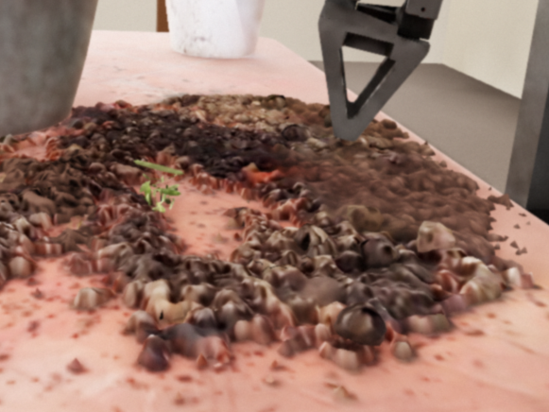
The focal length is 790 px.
Prompt: What's the spatial distance between the soil clod at <372, 328> and the grey plant pot at <26, 24>?
Response: 32.0 cm

Prompt: For the surface at <207, 255> and the grey plant pot at <26, 24>, whose distance to the camera is larger?
Response: the grey plant pot at <26, 24>

Prompt: What depth does the camera see the soil clod at <372, 328> at?
Response: 28.9 cm

Prompt: In terms of depth, which comes first from the camera: the surface at <102, 293> or the surface at <62, 14>?
Response: the surface at <102, 293>

Prompt: How far away does the surface at <14, 176> sit from the point where this was shot?
Response: 45.2 cm

Prompt: Is it the surface at <433, 189> or the surface at <243, 317> that's farther from the camera?
Response: the surface at <433, 189>

Prompt: Taking 10 cm as the threshold, is the surface at <233, 266> beyond it from the camera? Write 1 for yes and 0 for no.
Response: 1

